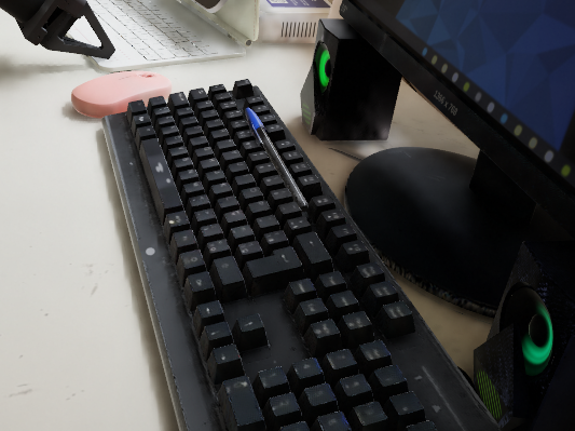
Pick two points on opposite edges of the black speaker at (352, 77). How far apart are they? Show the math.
Real size ≈ 10.2 cm
Edges: (338, 141), (362, 36)
Apparent size = √((362 - 338)² + (141 - 36)²) = 108 px
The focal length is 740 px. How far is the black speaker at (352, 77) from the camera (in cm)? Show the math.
Depth = focal length · real size / apparent size = 740 · 10.2 / 108 = 69.9 cm
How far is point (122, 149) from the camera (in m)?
0.626
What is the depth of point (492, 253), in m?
0.533
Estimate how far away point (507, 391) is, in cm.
39.3
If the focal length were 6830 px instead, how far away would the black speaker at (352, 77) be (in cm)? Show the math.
Depth = focal length · real size / apparent size = 6830 · 10.2 / 108 = 645.1 cm
